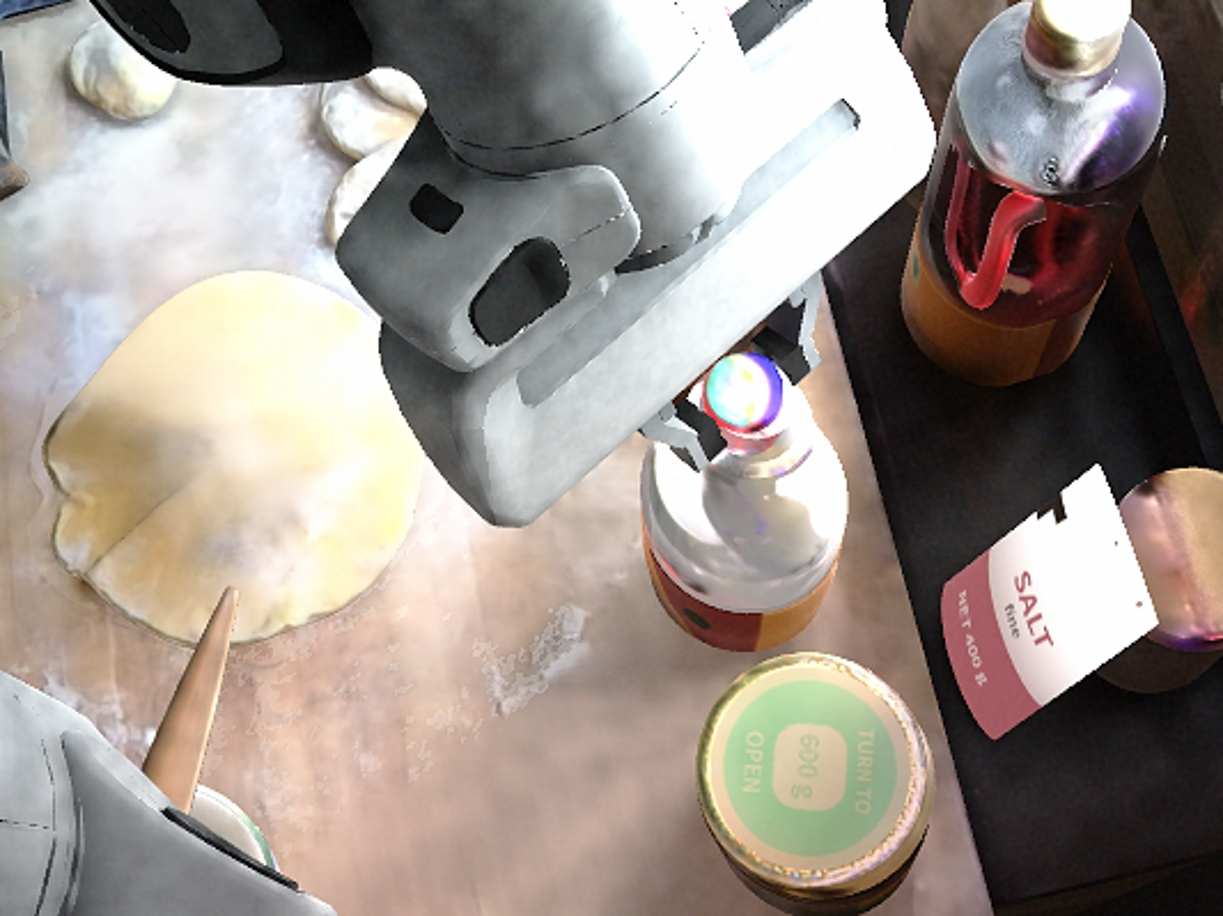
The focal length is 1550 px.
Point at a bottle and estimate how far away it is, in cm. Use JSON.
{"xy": [758, 508], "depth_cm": 57.6}
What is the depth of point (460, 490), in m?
0.488
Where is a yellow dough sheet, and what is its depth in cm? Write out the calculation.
Location: (203, 451)
Endpoints: (118, 612), (370, 319)
Size in pixels = sqrt((370 - 118)^2 + (612 - 319)^2) = 386 px
Real size: about 18.9 cm
Distance = focal length * real size / size in pixels = 1550 * 18.9 / 386 = 75.9 cm
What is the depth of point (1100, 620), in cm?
63.6
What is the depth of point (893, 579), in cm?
74.3
